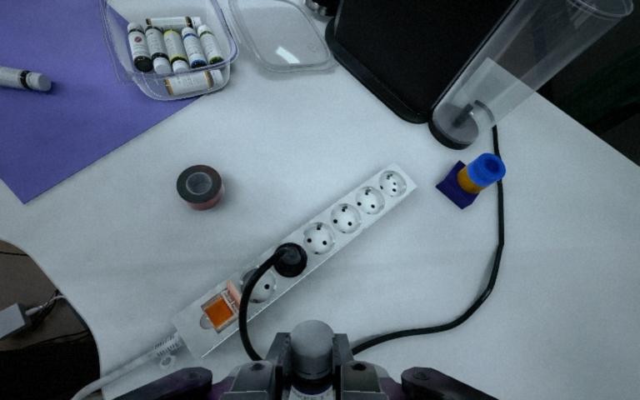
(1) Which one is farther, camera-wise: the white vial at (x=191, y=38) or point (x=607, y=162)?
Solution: point (x=607, y=162)
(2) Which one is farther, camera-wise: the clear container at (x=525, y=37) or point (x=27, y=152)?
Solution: point (x=27, y=152)
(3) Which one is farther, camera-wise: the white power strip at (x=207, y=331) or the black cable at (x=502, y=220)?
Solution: the black cable
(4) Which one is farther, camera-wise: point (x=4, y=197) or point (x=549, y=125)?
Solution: point (x=549, y=125)
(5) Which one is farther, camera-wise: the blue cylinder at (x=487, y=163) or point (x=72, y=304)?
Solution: the blue cylinder at (x=487, y=163)
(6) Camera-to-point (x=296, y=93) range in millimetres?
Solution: 453 millimeters
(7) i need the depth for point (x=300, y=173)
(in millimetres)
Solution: 399 millimeters
